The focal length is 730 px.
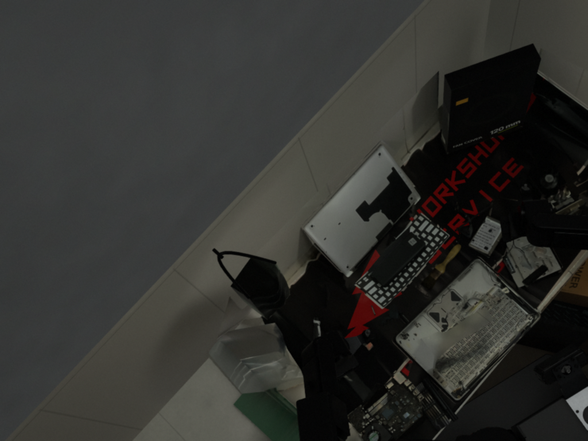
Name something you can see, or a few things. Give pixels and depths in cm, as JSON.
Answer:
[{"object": "silver laptop bottom cover", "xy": [340, 239], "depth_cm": 209.2}, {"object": "clear plastic bag", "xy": [263, 362], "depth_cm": 204.5}, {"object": "silver laptop chassis", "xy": [450, 351], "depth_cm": 199.8}, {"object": "silver optical drive", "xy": [530, 260], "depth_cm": 204.9}, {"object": "black fan cover box", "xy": [498, 93], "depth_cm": 194.3}, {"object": "silver hard drive", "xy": [482, 245], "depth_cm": 208.6}]

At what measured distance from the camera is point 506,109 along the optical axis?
2047 millimetres

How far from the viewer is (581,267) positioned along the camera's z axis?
7.125 feet

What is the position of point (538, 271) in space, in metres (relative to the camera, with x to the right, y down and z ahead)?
(0.677, 0.142, 2.024)

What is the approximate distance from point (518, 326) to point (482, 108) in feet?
1.970

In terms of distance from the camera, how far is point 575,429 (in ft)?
4.448

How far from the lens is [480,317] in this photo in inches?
79.35

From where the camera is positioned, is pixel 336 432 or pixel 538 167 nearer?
pixel 336 432

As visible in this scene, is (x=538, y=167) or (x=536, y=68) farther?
(x=538, y=167)

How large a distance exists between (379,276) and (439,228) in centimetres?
22.6

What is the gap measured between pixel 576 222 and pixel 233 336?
967 mm

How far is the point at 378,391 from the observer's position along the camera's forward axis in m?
2.003

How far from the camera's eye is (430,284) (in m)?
2.072

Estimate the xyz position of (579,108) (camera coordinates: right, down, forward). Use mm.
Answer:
(814, -320, 2087)

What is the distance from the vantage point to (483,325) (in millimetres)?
2007

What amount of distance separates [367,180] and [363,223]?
124 millimetres

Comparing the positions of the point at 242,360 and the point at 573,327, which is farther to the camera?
the point at 573,327

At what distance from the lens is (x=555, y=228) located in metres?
1.697
